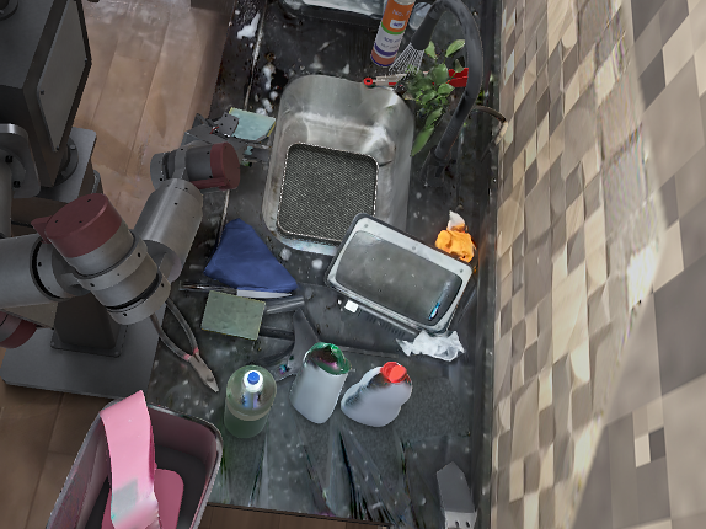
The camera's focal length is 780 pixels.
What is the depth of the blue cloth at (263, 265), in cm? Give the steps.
Actual size ≈ 16.4 cm
Edges: (219, 245), (296, 281)
Size in pixels = sqrt((296 - 219)^2 + (281 - 245)^2) = 85 px
Depth = focal length * actual size / size in pixels = 780 * 16.4 / 85 = 150.5 cm
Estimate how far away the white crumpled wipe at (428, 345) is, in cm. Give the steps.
Actual size ≈ 12.3 cm
Edges: (399, 345), (460, 345)
Size in pixels = 460 - 399 = 61 px
Depth = focal length * actual size / size in pixels = 780 * 12.3 / 61 = 157.3 cm
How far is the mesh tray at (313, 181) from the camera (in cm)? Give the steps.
Actual size ≈ 22.9 cm
Edges: (280, 188), (376, 203)
Size in pixels = sqrt((376 - 280)^2 + (203 - 188)^2) = 97 px
Depth = focal length * actual size / size in pixels = 780 * 22.9 / 97 = 184.1 cm
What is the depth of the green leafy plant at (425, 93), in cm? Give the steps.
Actual size ≈ 12.4 cm
Edges: (397, 82), (450, 103)
Size in pixels = sqrt((450 - 397)^2 + (103 - 82)^2) = 57 px
Depth = focal length * actual size / size in pixels = 780 * 12.4 / 57 = 169.7 cm
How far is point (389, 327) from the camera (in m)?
1.530
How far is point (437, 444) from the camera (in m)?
1.453
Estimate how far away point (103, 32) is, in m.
2.786
